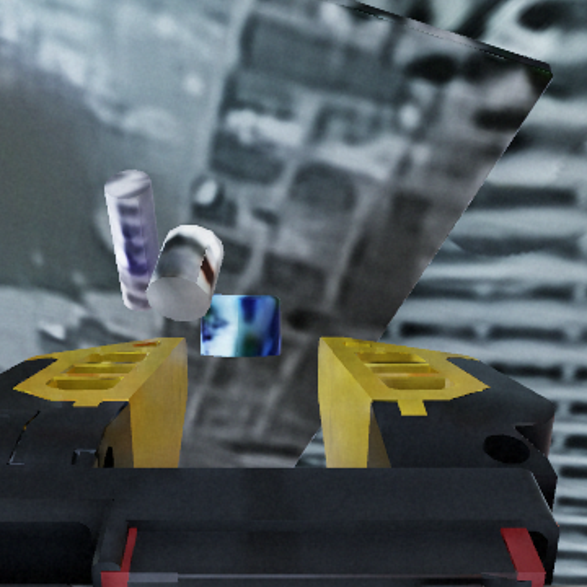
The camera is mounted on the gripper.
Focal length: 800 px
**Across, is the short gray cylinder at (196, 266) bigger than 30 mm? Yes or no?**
No

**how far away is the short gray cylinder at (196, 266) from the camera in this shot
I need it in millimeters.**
169 mm

